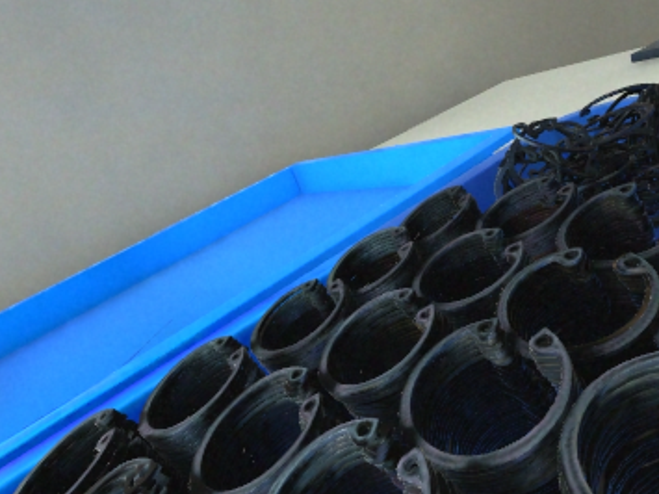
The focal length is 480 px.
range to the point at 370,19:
63.7 centimeters
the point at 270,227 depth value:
44.1 centimeters
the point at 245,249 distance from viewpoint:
40.1 centimeters
